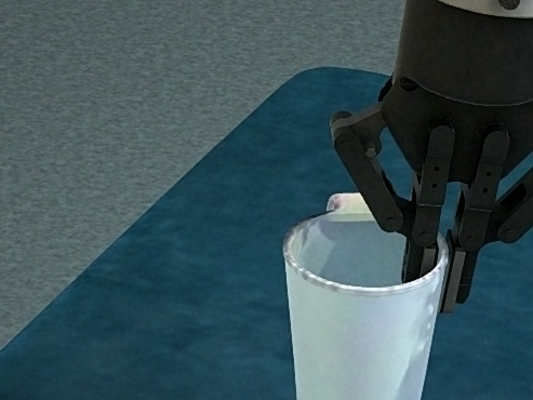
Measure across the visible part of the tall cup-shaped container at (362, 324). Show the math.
Actual size: about 7.2 cm
Endpoints: (289, 310), (432, 338)
Apparent size = sqrt((432 - 289)^2 + (338 - 310)^2) = 146 px
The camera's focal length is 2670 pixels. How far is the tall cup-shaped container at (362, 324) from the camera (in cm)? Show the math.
Depth = focal length * actual size / apparent size = 2670 * 7.2 / 146 = 131.7 cm
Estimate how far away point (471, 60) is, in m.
1.221
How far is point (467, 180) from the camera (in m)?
1.282
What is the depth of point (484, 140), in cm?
126.1
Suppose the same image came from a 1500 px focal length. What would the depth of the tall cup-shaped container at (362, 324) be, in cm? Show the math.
Depth = focal length * actual size / apparent size = 1500 * 7.2 / 146 = 74.0 cm
